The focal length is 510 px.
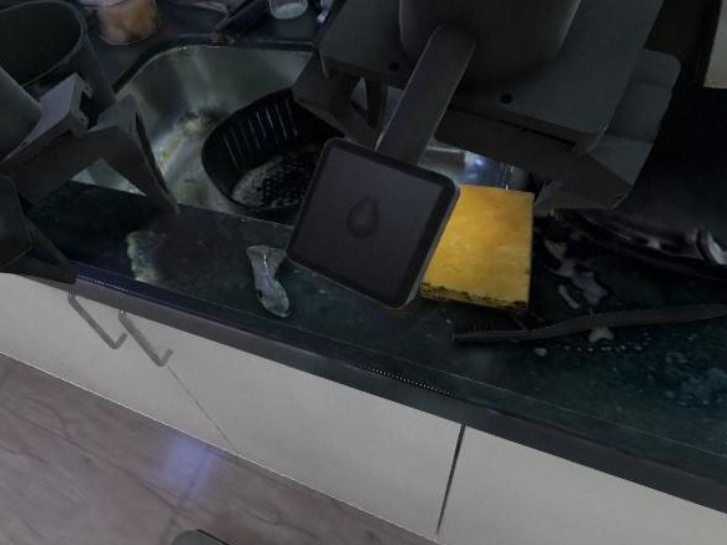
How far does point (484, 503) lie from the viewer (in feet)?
2.217

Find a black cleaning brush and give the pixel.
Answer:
(664, 316)

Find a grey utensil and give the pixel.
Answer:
(237, 8)

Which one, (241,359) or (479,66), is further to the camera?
(241,359)

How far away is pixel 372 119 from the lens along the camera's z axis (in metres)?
0.278

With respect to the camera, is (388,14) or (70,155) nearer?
(388,14)

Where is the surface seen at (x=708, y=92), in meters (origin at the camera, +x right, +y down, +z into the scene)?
(0.281, -0.152, 0.478)

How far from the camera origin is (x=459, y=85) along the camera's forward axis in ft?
0.589

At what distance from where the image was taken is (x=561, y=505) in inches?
22.80

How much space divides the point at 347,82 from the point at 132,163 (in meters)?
0.133

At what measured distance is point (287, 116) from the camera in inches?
27.92

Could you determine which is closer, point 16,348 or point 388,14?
point 388,14

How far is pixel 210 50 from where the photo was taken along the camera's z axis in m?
0.726

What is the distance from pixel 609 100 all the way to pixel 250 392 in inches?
23.32

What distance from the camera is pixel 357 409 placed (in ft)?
1.882

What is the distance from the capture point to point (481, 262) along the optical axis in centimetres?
40.9

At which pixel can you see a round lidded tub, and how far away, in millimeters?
(126, 29), 693 millimeters

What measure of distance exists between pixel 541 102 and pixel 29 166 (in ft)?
0.806

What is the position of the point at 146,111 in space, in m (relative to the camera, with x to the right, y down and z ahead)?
(-0.335, -0.247, 0.724)
